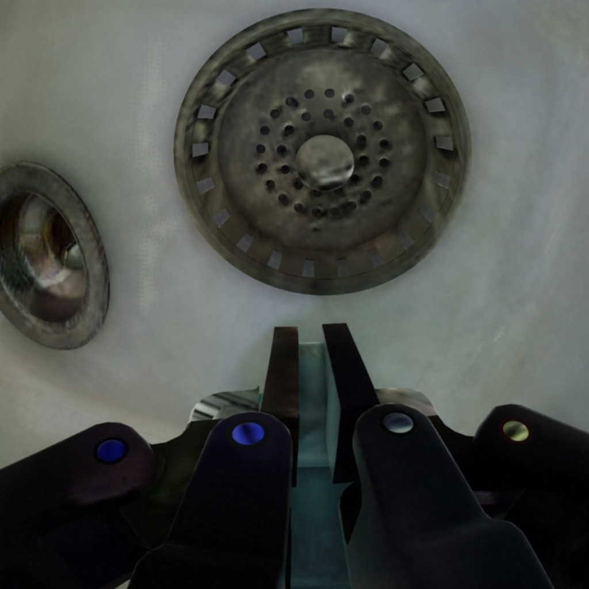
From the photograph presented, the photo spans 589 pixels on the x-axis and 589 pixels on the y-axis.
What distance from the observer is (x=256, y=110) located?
3.11 inches

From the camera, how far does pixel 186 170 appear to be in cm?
7.6

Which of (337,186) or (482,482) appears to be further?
(337,186)

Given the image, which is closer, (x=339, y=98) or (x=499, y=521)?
(x=499, y=521)

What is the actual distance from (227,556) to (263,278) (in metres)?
0.080

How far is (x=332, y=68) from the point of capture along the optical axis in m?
0.070

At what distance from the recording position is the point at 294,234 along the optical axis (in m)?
0.102

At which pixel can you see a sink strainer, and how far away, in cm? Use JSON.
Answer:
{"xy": [284, 127], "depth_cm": 8.2}

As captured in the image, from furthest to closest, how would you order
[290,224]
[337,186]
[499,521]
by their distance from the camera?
[290,224] > [337,186] > [499,521]

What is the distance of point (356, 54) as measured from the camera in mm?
67

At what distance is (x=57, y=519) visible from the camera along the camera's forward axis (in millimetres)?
21

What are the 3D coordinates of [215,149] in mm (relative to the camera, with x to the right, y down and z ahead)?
(-25, -46, 86)

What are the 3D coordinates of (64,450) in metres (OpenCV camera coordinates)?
(-0.033, 0.022, 0.030)

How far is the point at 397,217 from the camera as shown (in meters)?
0.095

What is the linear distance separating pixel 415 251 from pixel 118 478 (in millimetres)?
90

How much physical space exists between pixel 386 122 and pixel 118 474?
103mm

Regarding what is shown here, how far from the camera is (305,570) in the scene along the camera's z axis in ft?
0.168
